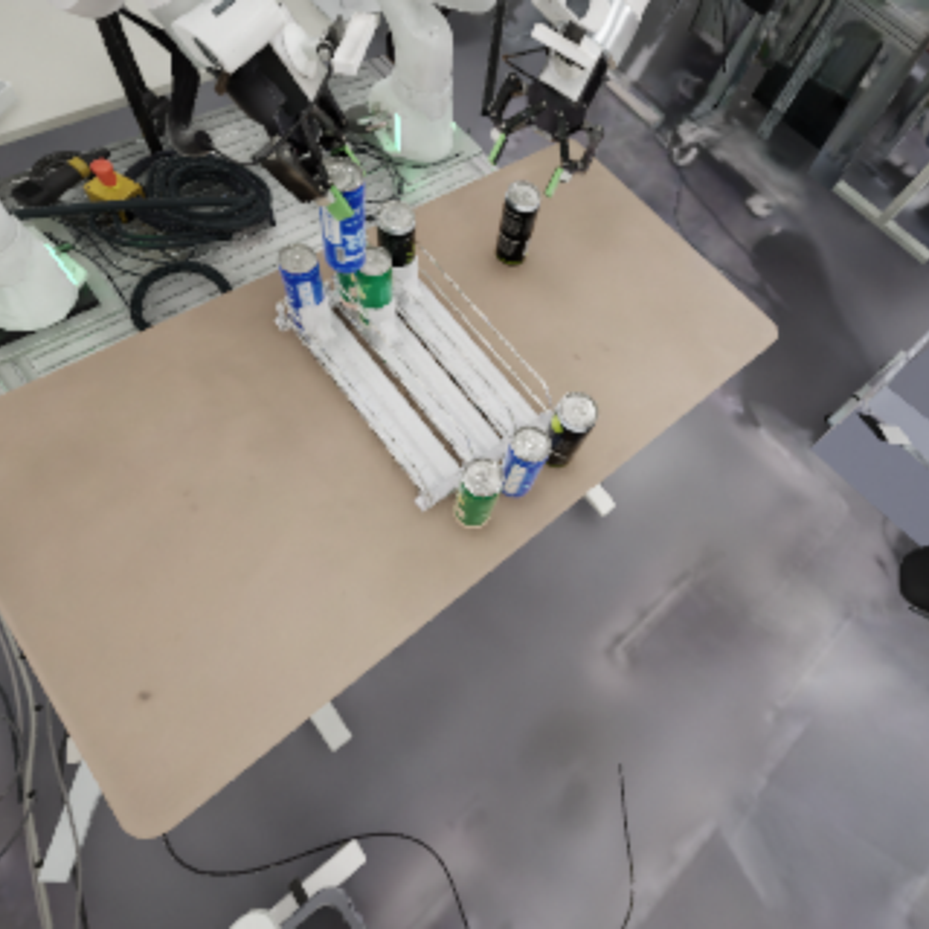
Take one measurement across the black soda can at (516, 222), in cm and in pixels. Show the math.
True size ≈ 13.3 cm
Opposite edges: (507, 263), (527, 180)
Size in pixels = √((527 - 507)² + (263 - 180)²) = 85 px
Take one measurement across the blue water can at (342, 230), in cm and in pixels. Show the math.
True size ≈ 13.1 cm
Opposite edges: (342, 156), (342, 272)
Size in pixels = 272 - 156 = 116 px
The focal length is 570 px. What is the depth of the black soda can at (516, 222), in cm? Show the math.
Distance from the camera = focal length × true size / size in pixels = 570 × 13.3 / 85 = 89.2 cm
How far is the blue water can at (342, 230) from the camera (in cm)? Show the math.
Distance from the camera = focal length × true size / size in pixels = 570 × 13.1 / 116 = 64.4 cm
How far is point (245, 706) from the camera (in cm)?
65.9
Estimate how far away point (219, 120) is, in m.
1.22
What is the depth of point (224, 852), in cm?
131.6
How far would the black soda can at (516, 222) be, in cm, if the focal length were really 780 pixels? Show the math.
Distance from the camera = focal length × true size / size in pixels = 780 × 13.3 / 85 = 122.0 cm
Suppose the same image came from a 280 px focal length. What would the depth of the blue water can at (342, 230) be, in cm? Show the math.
Distance from the camera = focal length × true size / size in pixels = 280 × 13.1 / 116 = 31.6 cm
